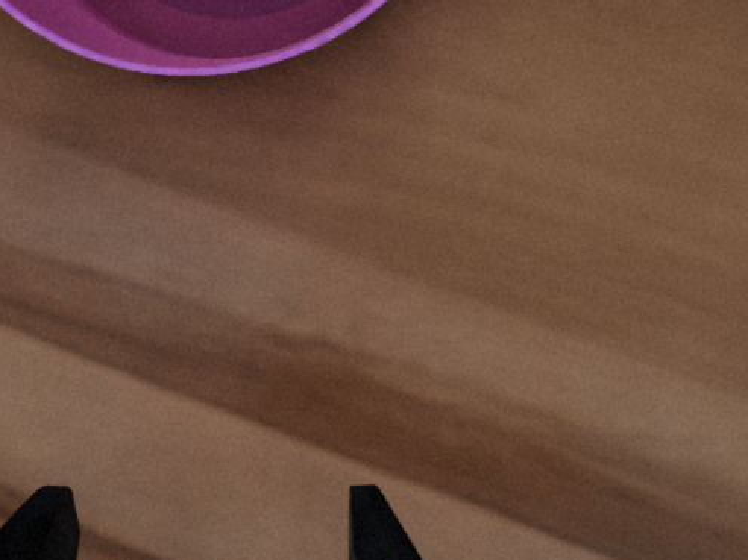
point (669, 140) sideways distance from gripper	right 9.6 cm
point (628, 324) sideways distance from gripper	right 8.9 cm
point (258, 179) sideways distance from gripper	right 0.3 cm
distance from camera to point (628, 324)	22.5 cm
